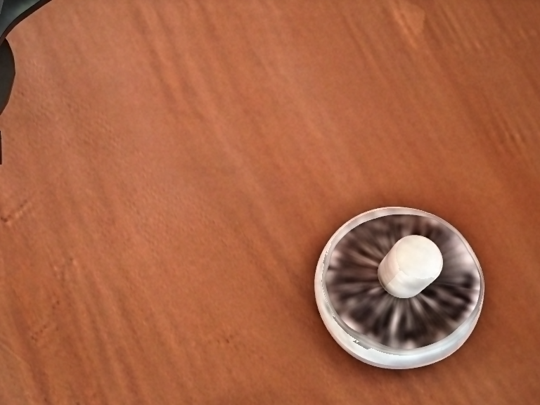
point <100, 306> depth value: 17.3 in.
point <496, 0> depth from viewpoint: 19.5 in.
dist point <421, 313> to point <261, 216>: 2.3 in.
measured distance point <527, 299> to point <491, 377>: 1.1 in.
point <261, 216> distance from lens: 18.0 in.
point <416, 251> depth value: 16.5 in.
